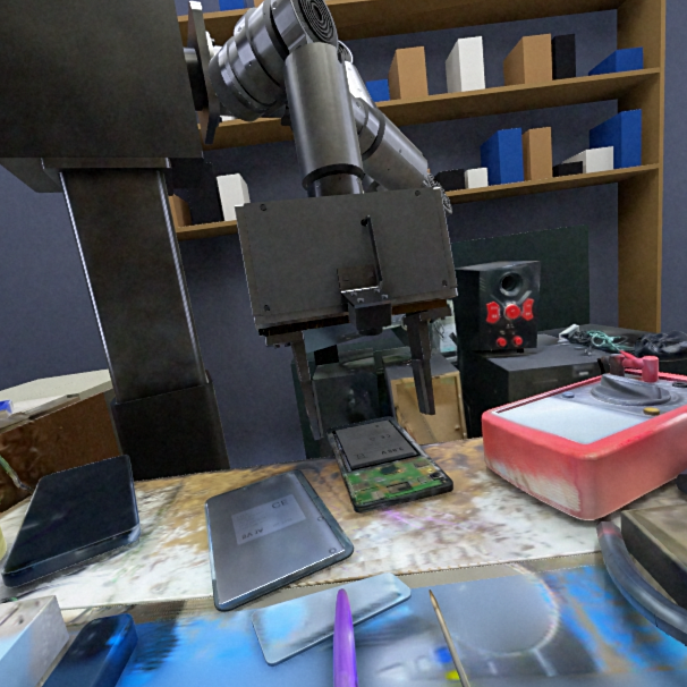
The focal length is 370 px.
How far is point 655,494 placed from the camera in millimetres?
228

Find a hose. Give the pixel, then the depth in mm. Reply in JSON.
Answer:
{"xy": [613, 554], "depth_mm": 168}

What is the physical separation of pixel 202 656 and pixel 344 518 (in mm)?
108

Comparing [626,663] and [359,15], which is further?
[359,15]

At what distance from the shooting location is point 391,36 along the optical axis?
5.287 ft

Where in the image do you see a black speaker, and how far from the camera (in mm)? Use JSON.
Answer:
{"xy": [488, 289], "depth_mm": 891}

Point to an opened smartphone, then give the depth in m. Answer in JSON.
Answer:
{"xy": [407, 474], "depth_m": 0.277}

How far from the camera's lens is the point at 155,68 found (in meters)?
0.559

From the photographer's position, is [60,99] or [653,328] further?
[653,328]

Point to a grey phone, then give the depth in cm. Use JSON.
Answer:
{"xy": [274, 520], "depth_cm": 24.6}

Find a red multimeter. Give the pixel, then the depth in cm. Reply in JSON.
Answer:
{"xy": [628, 446], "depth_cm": 21.0}

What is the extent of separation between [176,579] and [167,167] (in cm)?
57.7

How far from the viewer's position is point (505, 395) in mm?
852

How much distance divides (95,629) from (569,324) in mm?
1743

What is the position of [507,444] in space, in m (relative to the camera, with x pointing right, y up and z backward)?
(0.111, -0.069, -0.248)

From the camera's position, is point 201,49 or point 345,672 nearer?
point 345,672

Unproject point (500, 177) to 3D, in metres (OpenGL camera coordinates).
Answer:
(0.656, 0.693, -1.553)

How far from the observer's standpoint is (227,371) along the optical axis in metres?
1.788

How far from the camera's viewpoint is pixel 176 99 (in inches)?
22.56

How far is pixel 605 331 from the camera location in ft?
3.685

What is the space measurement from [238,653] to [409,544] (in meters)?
0.103

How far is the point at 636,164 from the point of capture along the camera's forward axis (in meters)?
1.567

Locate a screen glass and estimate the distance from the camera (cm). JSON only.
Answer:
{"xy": [290, 632], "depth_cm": 16.7}
